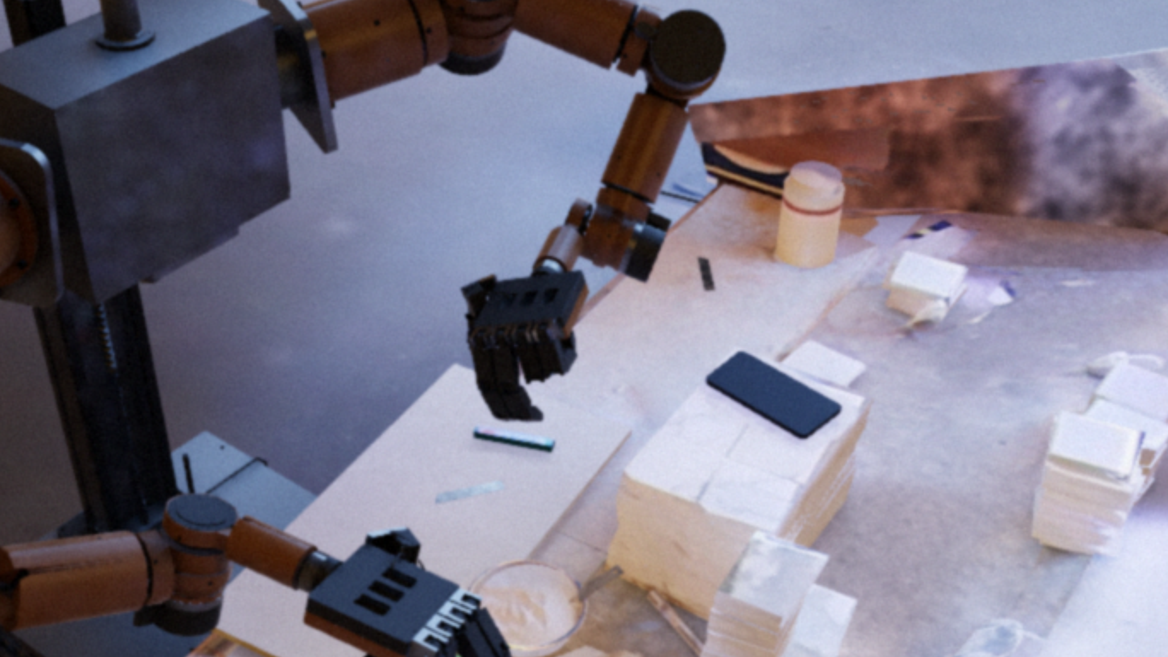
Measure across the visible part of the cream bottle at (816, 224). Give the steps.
Real size ≈ 9.6 cm
Opposite edges: (780, 219), (838, 228)
Apparent size = √((838 − 780)² + (228 − 219)²) = 59 px
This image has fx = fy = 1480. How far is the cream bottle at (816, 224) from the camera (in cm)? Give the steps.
Depth = focal length × real size ÷ apparent size = 1480 × 9.6 ÷ 59 = 240.8 cm
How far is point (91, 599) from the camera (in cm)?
149.2
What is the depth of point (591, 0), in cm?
196.9
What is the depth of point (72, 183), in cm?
170.5
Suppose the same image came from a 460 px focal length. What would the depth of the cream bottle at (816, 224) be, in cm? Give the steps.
Depth = focal length × real size ÷ apparent size = 460 × 9.6 ÷ 59 = 74.8 cm
